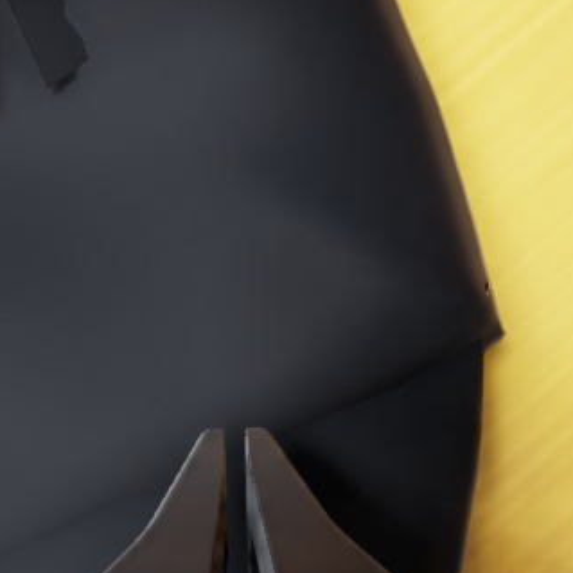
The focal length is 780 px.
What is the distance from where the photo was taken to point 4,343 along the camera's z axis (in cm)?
13.5

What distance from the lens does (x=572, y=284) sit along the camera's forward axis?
164 mm

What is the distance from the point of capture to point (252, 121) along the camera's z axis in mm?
143

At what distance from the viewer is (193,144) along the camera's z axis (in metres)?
0.143

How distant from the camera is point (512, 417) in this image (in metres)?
0.159

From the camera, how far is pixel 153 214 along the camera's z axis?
5.57 inches

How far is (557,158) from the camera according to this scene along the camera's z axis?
16.8 centimetres

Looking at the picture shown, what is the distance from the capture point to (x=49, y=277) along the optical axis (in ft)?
0.455

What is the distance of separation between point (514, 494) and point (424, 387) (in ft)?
0.118

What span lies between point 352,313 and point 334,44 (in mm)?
49

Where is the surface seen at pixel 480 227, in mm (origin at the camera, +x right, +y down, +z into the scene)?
(39, -12, 165)

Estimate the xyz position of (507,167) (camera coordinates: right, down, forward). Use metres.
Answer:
(0.045, -0.024, 0.167)

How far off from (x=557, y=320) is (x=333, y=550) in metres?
0.102

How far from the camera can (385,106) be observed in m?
0.147

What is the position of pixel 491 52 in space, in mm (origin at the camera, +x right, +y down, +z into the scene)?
(42, -48, 170)
